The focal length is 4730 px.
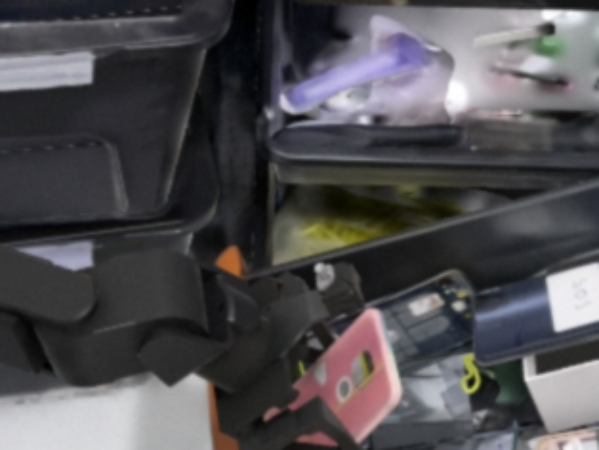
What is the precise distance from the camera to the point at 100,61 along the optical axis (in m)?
3.405

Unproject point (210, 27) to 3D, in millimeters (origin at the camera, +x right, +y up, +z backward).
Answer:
(-64, 142, -3406)

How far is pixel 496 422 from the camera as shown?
3.543 m

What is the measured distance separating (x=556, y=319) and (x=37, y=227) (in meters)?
0.411

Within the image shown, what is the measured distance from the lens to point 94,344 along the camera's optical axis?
3.160 meters

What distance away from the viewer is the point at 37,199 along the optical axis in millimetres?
3566

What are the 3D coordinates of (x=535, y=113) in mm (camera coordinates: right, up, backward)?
(181, 86, -3634)

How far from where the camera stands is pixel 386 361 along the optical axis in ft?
10.638

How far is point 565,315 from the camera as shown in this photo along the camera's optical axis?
3.500 meters

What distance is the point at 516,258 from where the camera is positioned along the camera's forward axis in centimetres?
354.0

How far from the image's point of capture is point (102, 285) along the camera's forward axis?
3174 millimetres

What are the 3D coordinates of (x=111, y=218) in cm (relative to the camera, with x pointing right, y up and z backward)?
(-14.4, 0.5, -361.9)

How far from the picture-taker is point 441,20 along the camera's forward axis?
3666mm
